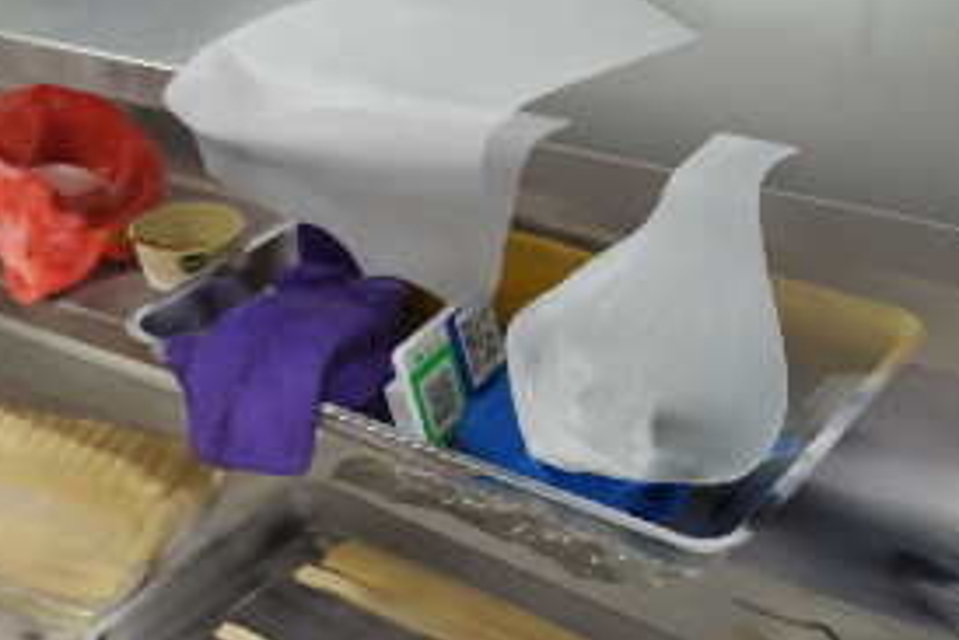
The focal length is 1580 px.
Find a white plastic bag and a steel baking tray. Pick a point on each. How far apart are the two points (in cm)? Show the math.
White plastic bag: at (589, 379), depth ≈ 108.3 cm
Steel baking tray: at (274, 540), depth ≈ 167.8 cm
Gap in the image plane ≈ 31.1 cm
Depth gap = 167.8 - 108.3 = 59.5 cm
Straight-line distance = sqrt(gap in the image plane^2 + depth gap^2) = sqrt(31.1^2 + 59.5^2) = 67.1 cm
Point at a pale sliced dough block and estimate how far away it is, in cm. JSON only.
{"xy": [61, 477], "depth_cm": 170.4}
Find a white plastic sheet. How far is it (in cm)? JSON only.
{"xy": [425, 106], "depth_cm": 115.2}
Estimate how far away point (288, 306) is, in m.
1.351
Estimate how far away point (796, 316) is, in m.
1.383
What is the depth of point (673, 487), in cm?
112.9
